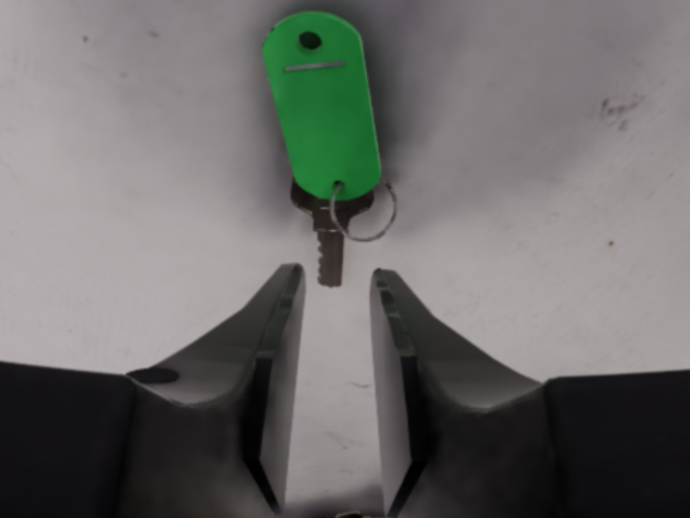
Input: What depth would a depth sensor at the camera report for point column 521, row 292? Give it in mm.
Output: 182
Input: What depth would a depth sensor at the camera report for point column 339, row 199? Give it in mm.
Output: 142
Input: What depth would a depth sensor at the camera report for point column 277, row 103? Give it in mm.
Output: 124
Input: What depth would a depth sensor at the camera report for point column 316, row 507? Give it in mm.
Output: 353
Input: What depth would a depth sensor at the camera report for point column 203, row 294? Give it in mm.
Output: 181
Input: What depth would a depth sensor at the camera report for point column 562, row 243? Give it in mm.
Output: 164
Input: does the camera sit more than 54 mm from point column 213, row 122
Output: yes
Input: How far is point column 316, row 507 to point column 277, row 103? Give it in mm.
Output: 305
